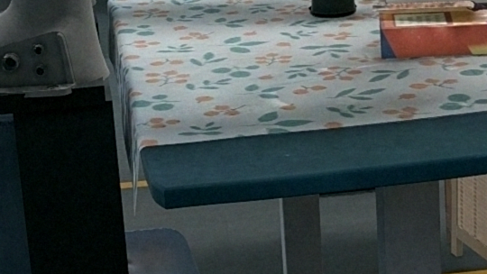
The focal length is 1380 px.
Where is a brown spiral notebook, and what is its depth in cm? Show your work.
Position in the image: (455, 7)
Edges: (372, 8), (484, 5)
Size in pixels = sqrt((484 - 372)^2 + (8 - 5)^2) = 112 px
Physical size: about 18.6 cm
Depth = focal length * physical size / size in pixels = 1380 * 18.6 / 112 = 229.2 cm
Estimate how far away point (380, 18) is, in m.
2.173
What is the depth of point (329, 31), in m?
2.298
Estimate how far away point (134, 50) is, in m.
2.224
